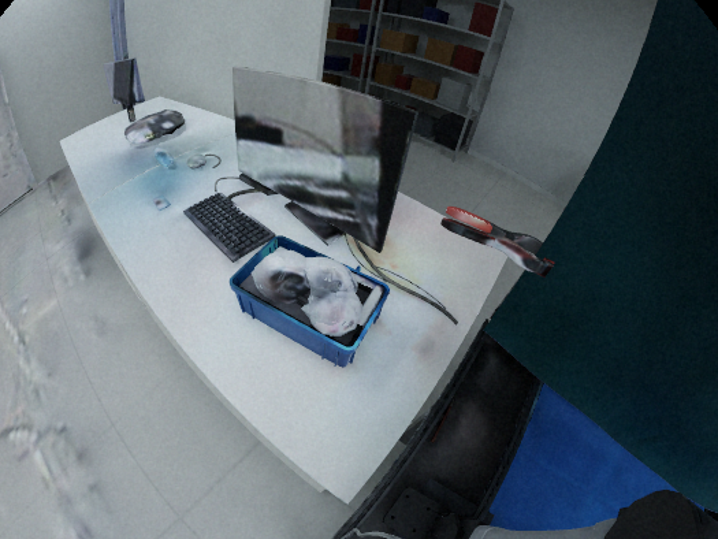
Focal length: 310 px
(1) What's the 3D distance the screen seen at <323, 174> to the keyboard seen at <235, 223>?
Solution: Around 28.3 cm, point to point.
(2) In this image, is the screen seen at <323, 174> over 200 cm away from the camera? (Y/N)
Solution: N
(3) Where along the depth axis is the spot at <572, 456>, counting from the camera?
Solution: Around 43.9 cm.
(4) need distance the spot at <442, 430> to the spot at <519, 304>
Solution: That's roughly 27.9 cm.
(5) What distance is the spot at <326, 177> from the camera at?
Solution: It's about 65.1 cm away.
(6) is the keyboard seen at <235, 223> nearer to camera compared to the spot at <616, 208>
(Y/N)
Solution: N
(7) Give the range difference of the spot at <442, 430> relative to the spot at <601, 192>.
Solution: By about 11.9 cm.
